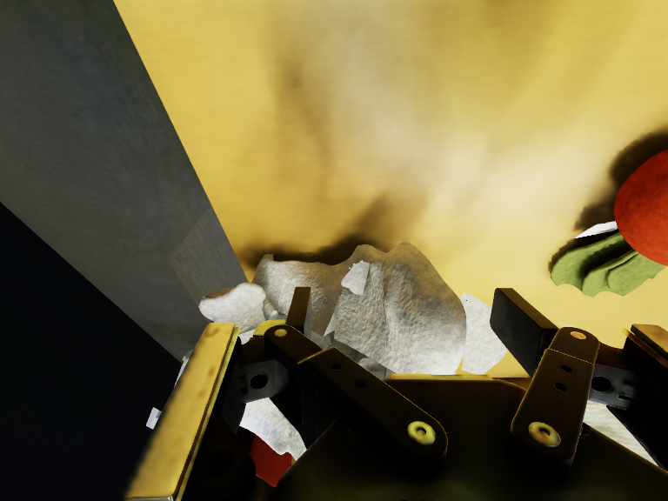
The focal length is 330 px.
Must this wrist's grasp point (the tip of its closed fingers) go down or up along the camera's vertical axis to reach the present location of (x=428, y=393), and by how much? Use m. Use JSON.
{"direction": "down", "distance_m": 0.019}

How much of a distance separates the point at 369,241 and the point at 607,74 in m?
0.16

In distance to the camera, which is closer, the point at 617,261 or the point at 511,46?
the point at 511,46

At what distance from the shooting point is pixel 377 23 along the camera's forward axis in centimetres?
14.4

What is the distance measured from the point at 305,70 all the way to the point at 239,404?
0.491ft

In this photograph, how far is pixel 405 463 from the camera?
2.56 inches

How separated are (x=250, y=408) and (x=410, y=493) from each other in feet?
0.56

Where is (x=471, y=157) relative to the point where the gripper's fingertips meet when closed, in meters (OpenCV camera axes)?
(0.048, -0.072, 0.024)

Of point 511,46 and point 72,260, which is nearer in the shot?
point 511,46

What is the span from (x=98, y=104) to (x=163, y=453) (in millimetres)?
1213

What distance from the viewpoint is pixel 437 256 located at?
0.26 meters

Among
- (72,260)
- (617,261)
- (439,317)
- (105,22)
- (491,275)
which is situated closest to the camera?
(439,317)

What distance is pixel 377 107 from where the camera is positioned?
17.3 centimetres

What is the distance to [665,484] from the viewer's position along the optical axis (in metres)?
0.06

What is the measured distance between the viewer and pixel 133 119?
995 mm

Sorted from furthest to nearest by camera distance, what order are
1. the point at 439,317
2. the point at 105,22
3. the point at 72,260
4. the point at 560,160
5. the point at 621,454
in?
the point at 72,260 > the point at 105,22 > the point at 560,160 > the point at 439,317 > the point at 621,454

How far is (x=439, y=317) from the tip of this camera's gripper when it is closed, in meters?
0.04

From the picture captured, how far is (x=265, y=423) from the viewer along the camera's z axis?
210 mm

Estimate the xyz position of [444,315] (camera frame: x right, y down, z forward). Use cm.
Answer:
(4.6, 2.7, 13.6)

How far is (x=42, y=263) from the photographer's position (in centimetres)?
148.7

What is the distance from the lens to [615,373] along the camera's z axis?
0.338 ft

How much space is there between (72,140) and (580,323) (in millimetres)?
1393

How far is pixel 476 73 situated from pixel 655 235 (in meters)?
0.12

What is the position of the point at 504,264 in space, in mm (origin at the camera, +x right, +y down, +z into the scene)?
(138, 12, 264)

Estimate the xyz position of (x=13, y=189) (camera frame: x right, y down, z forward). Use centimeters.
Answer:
(-123.0, -23.5, 125.6)

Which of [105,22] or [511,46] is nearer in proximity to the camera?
[511,46]

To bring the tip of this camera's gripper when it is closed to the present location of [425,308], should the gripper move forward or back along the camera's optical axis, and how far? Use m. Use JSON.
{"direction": "back", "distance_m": 0.028}
